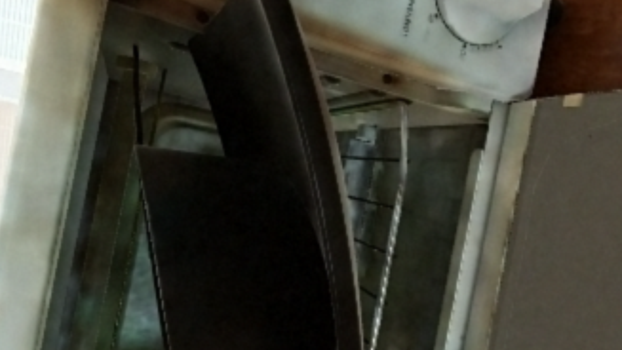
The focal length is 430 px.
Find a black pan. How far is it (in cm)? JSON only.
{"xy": [244, 339], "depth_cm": 9.3}
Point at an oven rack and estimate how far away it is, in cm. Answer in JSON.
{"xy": [404, 136], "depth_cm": 18.3}
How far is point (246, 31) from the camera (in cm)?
12.1
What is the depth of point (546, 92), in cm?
21.4
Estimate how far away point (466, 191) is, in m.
0.199
